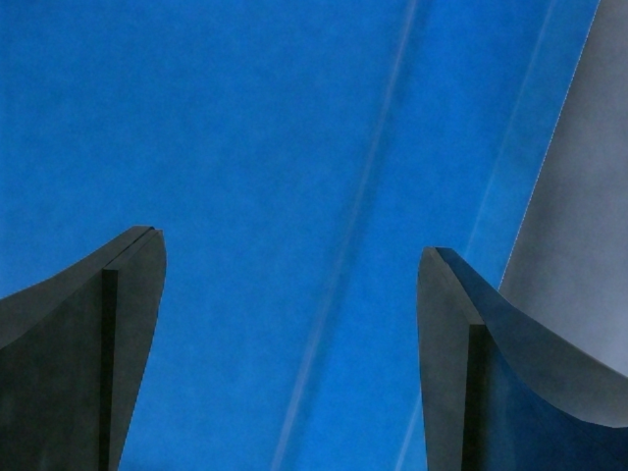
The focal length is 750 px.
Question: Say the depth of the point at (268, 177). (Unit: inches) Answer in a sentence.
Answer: The depth is 14.0 in.

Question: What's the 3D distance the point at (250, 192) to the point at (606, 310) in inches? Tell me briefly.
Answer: Somewhere around 6.6 in.

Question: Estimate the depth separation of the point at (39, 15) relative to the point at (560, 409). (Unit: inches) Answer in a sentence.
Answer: It's 10.4 in deeper.

